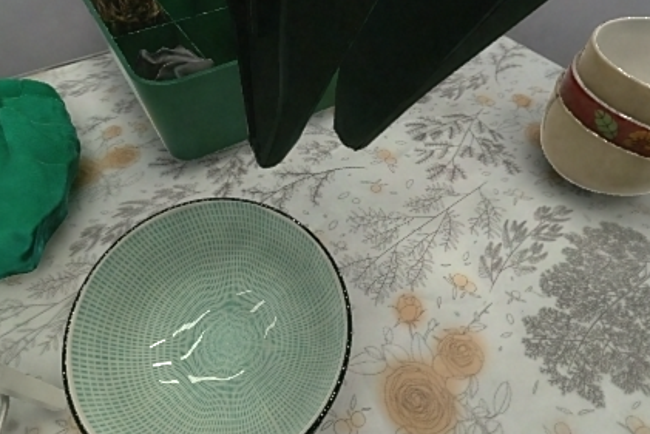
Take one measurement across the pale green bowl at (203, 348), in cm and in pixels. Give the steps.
True size: about 11.2 cm
Edges: (63, 345), (352, 345)
Apparent size = 352 - 63 = 289 px
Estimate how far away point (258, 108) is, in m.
0.111
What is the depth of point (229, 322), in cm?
19.5
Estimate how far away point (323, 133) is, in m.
0.359
